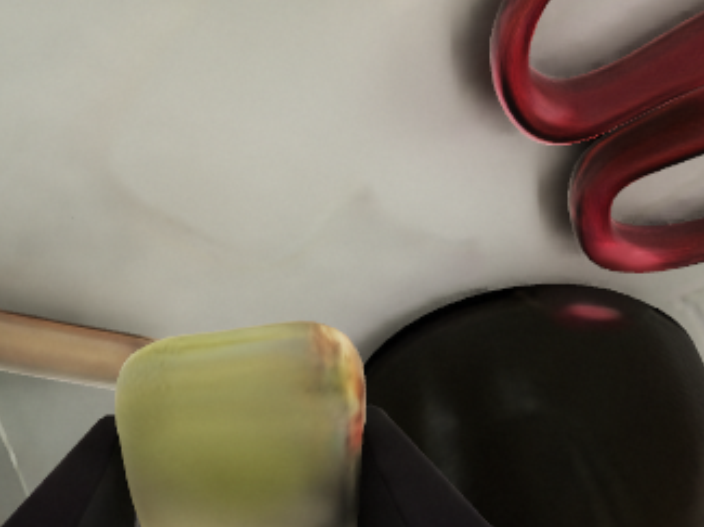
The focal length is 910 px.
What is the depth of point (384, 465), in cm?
9.1
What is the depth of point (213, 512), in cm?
10.5
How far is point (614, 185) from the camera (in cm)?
15.4
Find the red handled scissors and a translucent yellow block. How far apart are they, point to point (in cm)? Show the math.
Red handled scissors: pixel (685, 111), depth ≈ 14.6 cm
Translucent yellow block: pixel (265, 504), depth ≈ 10.4 cm
Offset across the image ≈ 8.3 cm
Depth offset = 14.6 − 10.4 = 4.2 cm
Straight-line distance = √(offset across the image² + depth offset²) = √(8.3² + 4.2²) = 9.3 cm
